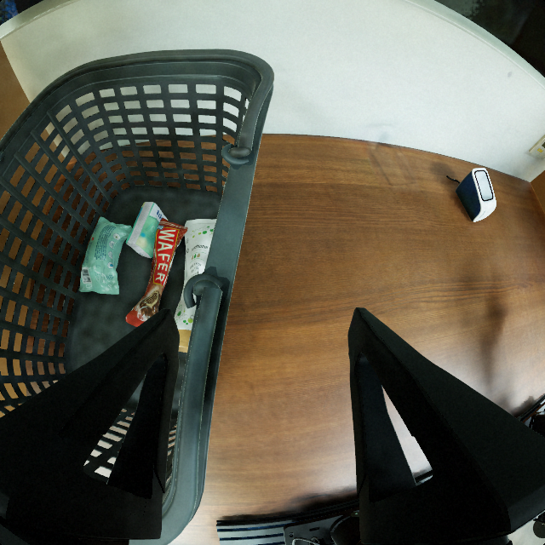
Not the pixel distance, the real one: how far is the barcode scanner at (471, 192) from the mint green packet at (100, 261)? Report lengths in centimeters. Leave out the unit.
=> 77.9
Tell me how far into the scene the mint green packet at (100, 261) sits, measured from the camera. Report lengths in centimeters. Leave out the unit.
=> 33.2
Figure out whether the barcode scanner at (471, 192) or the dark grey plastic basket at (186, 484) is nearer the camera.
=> dark grey plastic basket
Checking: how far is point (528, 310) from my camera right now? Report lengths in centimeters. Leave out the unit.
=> 47.3
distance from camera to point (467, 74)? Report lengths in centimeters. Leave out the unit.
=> 34.6
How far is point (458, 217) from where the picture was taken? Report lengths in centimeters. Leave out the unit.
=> 53.2
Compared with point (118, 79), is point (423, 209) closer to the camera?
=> no
